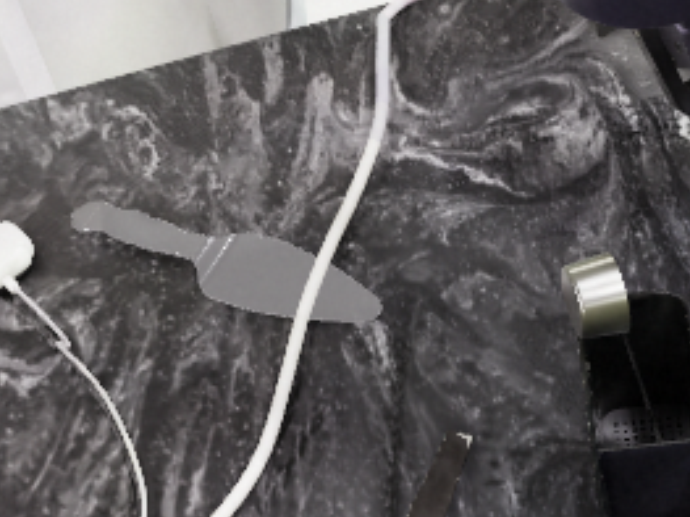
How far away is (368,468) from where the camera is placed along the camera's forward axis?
1.01m

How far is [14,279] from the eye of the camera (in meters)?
1.16

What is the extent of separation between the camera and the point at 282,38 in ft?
4.13

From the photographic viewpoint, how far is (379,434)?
1.03 m

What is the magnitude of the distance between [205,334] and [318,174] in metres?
0.14

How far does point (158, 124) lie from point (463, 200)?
23.8 centimetres

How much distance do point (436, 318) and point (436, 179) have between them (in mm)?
115

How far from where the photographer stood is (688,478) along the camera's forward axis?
0.89 meters

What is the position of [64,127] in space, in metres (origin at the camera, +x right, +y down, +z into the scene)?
(-0.205, -0.096, 1.242)

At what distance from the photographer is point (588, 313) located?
34.61 inches

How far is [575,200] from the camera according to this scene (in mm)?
1112

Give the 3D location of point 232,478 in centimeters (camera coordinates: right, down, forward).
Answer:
(-6.7, 13.2, 102.5)

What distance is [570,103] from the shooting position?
3.825 feet

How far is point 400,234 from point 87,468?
25.2cm
